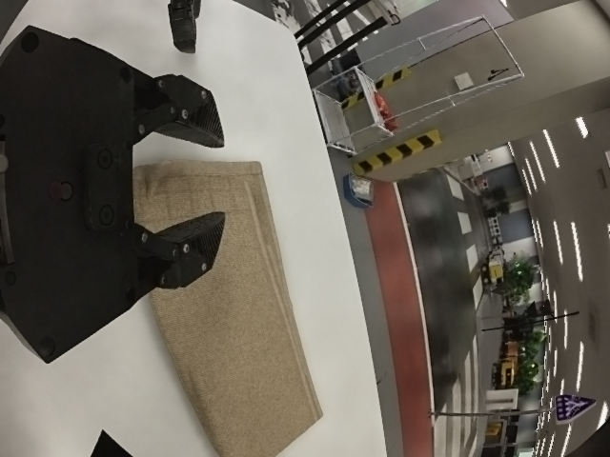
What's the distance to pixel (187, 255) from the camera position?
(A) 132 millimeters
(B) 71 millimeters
(A)
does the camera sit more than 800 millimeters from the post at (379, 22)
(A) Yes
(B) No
(A)
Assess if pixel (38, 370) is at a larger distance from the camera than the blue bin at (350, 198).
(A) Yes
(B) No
(B)
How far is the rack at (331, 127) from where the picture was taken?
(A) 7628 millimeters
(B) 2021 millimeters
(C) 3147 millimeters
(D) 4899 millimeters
(B)
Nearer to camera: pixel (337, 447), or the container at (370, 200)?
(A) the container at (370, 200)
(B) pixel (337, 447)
(B)
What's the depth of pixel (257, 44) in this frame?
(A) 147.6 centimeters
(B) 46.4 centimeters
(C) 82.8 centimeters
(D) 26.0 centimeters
(B)
